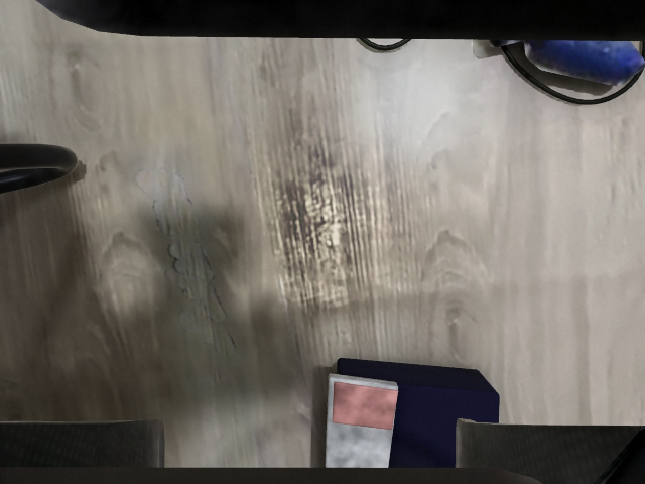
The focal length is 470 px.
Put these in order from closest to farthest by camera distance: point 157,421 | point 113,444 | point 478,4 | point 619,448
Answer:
point 478,4 → point 619,448 → point 113,444 → point 157,421

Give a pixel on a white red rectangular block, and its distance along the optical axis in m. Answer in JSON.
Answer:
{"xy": [367, 402], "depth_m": 0.335}

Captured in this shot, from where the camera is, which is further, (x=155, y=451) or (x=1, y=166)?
(x=1, y=166)

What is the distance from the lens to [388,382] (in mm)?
339

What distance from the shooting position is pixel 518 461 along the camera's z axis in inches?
2.57

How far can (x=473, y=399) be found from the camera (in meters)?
0.346

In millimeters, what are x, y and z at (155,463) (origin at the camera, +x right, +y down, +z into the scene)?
(-32, 43, 90)

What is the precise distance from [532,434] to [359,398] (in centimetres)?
28.7

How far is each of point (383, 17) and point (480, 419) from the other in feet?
1.238

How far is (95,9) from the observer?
17mm

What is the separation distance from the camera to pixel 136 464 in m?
0.081

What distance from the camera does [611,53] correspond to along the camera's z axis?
1.096 ft

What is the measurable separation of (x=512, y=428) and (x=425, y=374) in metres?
0.315

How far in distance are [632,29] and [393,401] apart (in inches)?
13.49

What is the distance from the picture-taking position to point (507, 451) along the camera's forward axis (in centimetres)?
6.9

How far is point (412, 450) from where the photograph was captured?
350 millimetres

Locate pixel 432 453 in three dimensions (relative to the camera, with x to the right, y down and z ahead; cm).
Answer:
(8.3, 15.9, 35.1)

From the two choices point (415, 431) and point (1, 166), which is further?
point (415, 431)
